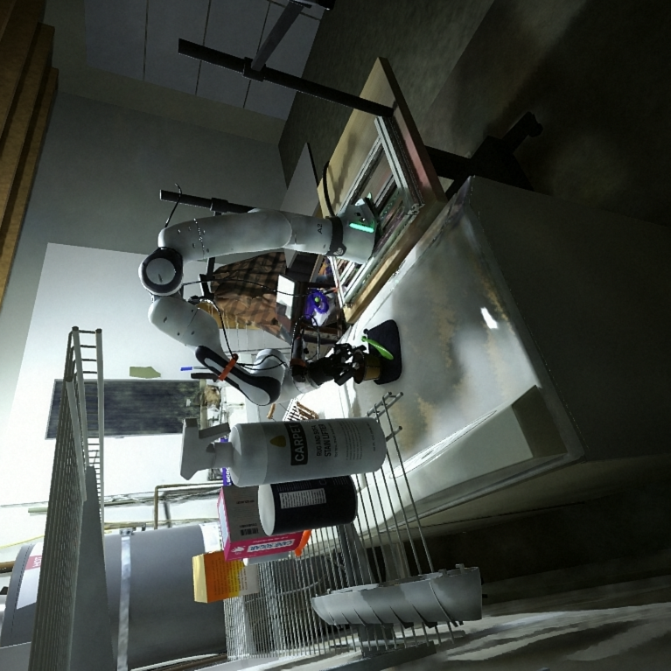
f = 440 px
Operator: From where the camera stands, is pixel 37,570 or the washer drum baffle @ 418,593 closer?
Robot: the washer drum baffle @ 418,593
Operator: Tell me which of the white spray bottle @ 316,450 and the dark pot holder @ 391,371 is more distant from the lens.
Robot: the dark pot holder
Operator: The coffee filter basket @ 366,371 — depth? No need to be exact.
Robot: 1.18 m
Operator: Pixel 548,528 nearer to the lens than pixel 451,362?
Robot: no
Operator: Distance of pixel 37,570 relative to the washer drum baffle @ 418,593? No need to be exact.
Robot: 1.64 m
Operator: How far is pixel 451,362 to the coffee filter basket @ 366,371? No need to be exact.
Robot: 0.28 m
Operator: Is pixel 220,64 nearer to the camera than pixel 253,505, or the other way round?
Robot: pixel 253,505
